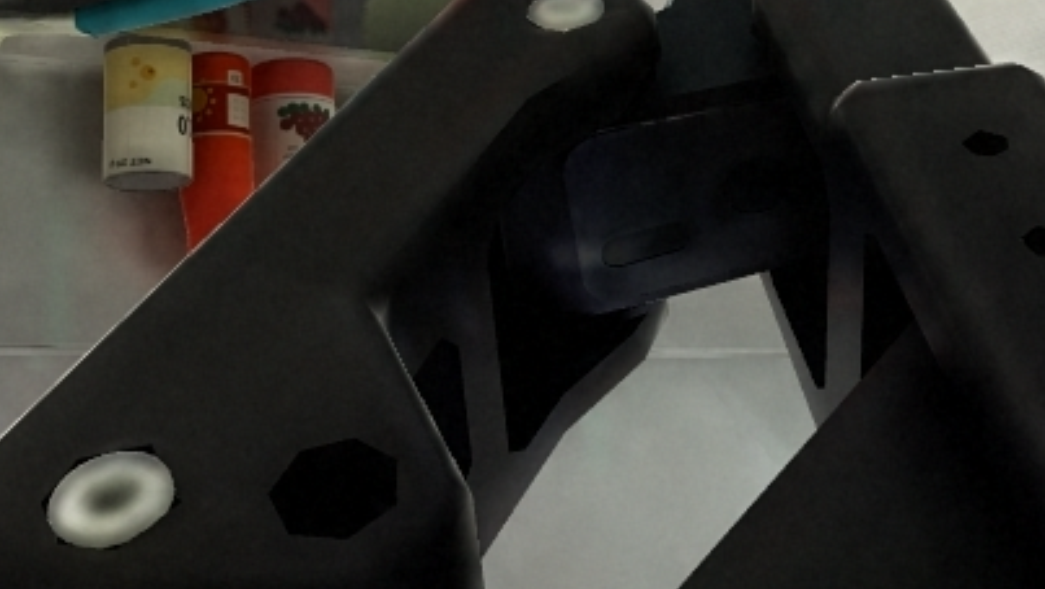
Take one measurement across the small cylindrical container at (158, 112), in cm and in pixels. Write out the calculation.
Real size ≈ 2.8 cm
Endpoints: (104, 112), (191, 112)
Apparent size = 191 - 104 = 87 px
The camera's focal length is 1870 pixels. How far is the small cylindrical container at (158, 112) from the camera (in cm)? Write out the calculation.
Distance from the camera = focal length · real size / apparent size = 1870 · 2.8 / 87 = 60.2 cm
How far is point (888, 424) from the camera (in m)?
0.092
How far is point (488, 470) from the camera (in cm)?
11.3
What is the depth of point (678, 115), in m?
0.121
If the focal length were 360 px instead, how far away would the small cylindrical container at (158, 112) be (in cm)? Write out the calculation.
Distance from the camera = focal length · real size / apparent size = 360 · 2.8 / 87 = 11.6 cm
